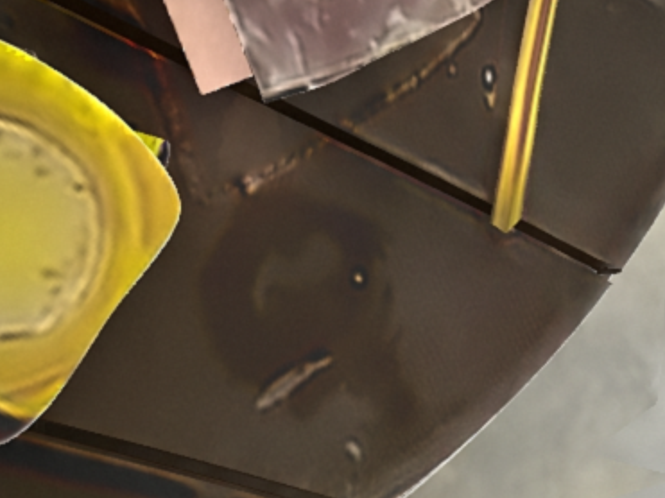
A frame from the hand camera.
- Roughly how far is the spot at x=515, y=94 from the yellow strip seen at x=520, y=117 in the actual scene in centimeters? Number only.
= 0.8
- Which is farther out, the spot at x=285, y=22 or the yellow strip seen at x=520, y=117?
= yellow strip seen at x=520, y=117
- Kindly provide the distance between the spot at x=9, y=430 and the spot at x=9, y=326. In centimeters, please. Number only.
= 2.2
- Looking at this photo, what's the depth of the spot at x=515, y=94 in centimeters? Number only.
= 36.0
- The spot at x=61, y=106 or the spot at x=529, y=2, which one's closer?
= spot at x=61, y=106
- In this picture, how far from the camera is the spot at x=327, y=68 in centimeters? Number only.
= 28.1
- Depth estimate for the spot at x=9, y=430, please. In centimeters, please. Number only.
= 23.7
